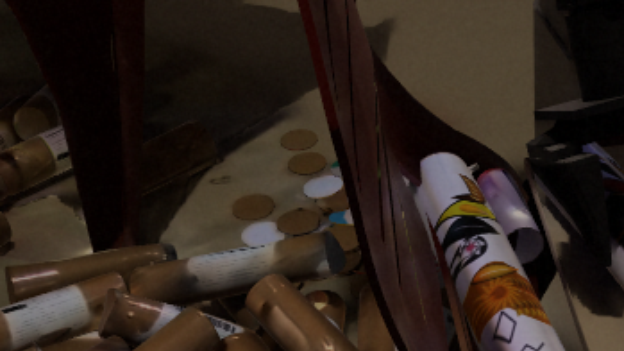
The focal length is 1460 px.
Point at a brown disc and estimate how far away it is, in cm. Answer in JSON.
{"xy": [283, 224], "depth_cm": 174.2}
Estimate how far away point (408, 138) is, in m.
1.029
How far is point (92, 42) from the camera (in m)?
1.564
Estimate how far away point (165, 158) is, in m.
1.798
